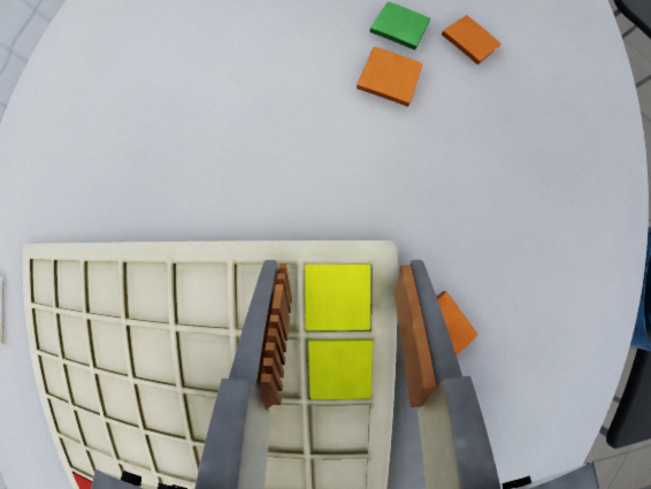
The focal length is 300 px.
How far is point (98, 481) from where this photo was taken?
3.0 cm

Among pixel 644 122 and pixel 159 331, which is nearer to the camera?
pixel 159 331

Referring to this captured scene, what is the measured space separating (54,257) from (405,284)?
0.174 meters

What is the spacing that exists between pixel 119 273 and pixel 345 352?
109 mm

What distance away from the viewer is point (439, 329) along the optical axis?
68 mm

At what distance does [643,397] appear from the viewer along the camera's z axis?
361 mm

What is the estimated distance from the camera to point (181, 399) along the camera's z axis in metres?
0.113

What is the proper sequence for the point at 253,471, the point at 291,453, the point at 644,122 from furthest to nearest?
the point at 644,122, the point at 291,453, the point at 253,471

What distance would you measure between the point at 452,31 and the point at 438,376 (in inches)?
6.18

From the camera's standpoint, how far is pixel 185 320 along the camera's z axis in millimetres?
117

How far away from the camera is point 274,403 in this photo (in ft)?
0.226

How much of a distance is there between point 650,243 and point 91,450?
1.740 ft

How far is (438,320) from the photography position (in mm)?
70

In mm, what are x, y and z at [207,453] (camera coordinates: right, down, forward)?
(-22, 38, 43)

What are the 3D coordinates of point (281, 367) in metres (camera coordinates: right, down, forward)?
(-0.012, 0.032, 0.073)

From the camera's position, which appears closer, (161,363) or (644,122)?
(161,363)

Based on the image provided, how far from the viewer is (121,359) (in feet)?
0.385

